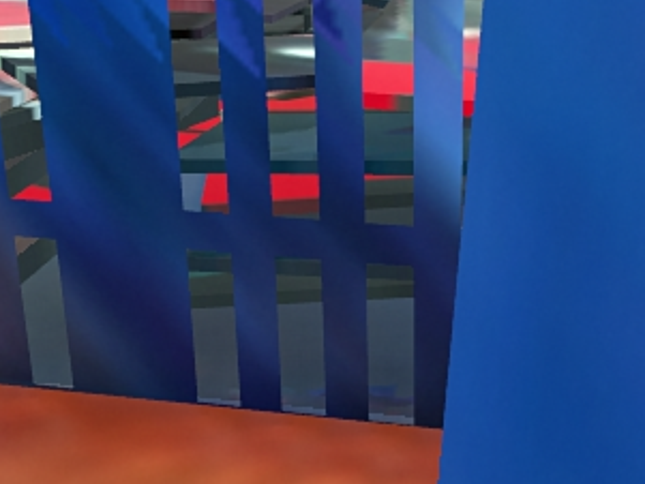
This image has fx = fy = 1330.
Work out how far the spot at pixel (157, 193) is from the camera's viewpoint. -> approximately 10.6 centimeters
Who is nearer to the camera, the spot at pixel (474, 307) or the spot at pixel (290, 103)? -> the spot at pixel (474, 307)
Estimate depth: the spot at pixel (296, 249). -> approximately 10.5 centimeters
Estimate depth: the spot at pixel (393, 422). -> approximately 11.0 centimeters
